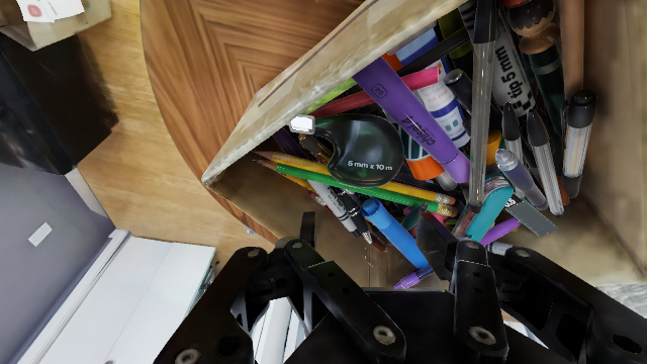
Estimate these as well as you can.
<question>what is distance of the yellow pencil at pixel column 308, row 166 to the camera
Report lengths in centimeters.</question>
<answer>20 centimetres</answer>
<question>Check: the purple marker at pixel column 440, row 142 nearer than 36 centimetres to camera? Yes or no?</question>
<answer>Yes</answer>
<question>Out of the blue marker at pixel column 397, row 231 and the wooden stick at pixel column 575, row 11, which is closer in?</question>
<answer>The wooden stick</answer>
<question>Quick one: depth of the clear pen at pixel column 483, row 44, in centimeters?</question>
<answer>13 centimetres</answer>
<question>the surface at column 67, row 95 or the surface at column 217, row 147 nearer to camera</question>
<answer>The surface at column 217, row 147</answer>
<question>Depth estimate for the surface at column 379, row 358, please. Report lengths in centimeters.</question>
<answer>7 centimetres</answer>
